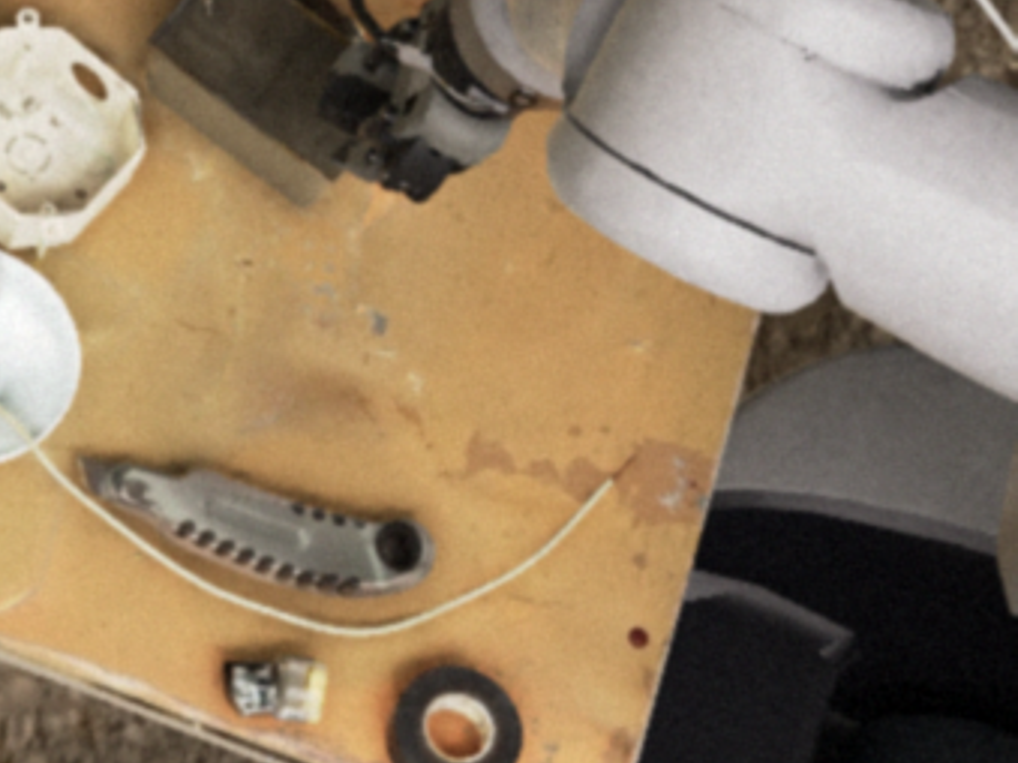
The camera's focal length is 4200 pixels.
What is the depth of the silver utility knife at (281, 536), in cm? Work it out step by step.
Actual size ~ 15.8 cm
Endpoints: (87, 489), (429, 573)
Size in the image = sqrt((429 - 87)**2 + (573 - 489)**2) = 352 px
Distance = focal length * actual size / size in the image = 4200 * 15.8 / 352 = 188.5 cm
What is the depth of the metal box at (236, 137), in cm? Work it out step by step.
Actual size ~ 10.2 cm
Endpoints: (144, 67), (318, 199)
Size in the image = sqrt((318 - 144)**2 + (199 - 67)**2) = 218 px
Distance = focal length * actual size / size in the image = 4200 * 10.2 / 218 = 196.5 cm
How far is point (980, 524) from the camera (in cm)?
233.5
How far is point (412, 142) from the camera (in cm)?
178.4
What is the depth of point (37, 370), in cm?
187.5
